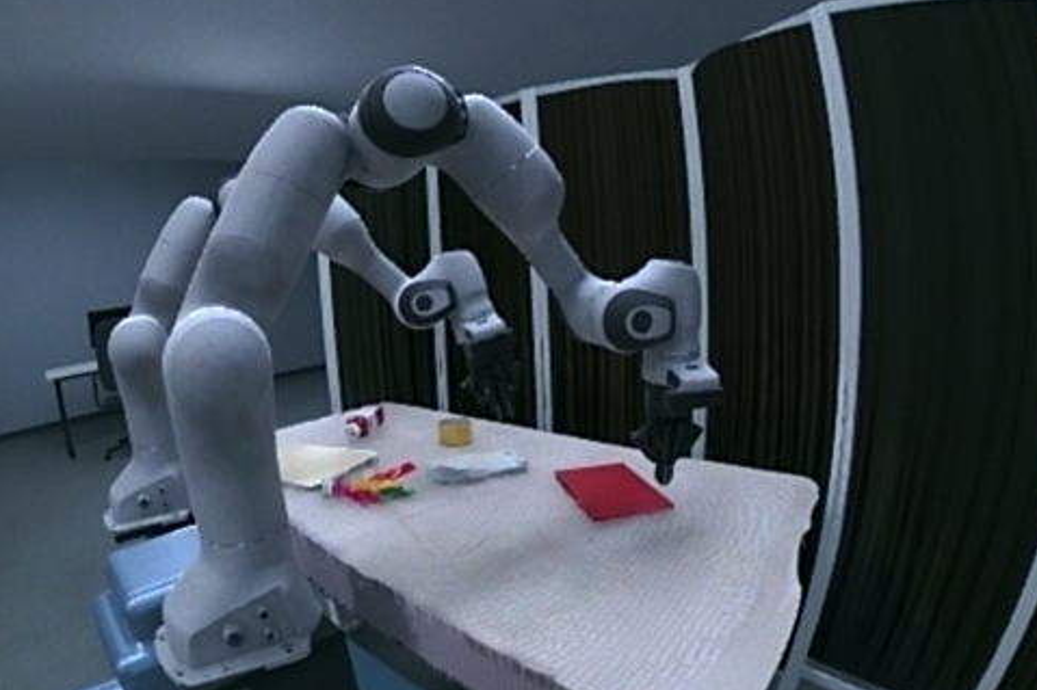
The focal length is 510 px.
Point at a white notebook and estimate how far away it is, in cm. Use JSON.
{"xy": [475, 466], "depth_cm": 108.7}
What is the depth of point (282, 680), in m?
0.505
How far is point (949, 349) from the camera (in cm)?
69.0
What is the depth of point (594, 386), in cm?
153.8
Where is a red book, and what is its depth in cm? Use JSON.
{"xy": [626, 494], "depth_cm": 88.7}
